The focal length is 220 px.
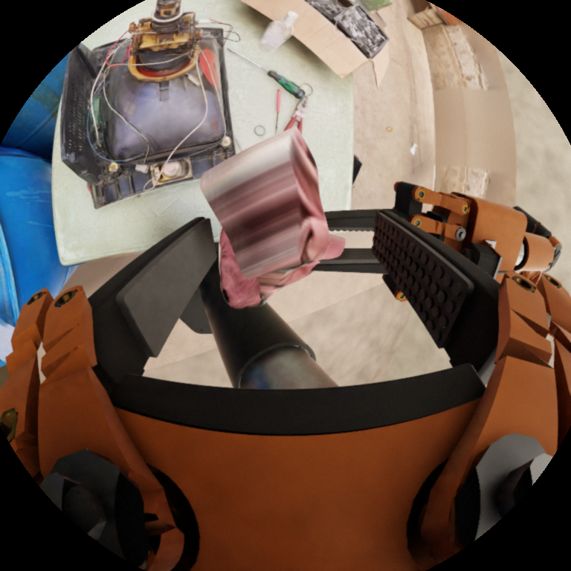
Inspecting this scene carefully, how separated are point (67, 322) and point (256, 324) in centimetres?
36.2

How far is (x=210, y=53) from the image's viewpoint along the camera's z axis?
22.7 cm

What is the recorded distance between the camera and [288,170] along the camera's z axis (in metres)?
0.06

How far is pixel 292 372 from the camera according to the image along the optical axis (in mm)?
282

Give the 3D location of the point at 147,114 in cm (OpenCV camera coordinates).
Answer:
(-22.7, -28.2, 23.1)

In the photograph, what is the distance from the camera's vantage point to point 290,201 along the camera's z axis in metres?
0.07

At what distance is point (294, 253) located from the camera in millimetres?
71

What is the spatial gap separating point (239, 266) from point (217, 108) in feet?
1.36

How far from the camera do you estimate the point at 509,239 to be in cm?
11.3

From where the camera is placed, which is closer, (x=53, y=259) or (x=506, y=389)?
(x=506, y=389)

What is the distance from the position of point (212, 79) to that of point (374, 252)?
434 millimetres

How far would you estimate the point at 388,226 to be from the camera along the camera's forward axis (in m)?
0.08

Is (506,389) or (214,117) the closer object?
(506,389)

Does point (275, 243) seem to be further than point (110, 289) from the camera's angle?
Yes

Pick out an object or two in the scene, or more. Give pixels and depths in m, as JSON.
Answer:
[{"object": "pinkish red cloth", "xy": [265, 209], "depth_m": 0.069}, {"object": "green handled screwdriver", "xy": [292, 91], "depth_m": 0.418}, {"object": "translucent plastic bottle", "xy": [275, 39], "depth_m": 0.285}]

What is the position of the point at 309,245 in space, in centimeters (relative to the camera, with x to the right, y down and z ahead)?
(0.9, -1.4, 7.7)

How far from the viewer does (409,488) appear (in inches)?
0.40

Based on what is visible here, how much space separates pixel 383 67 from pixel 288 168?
2.578 feet
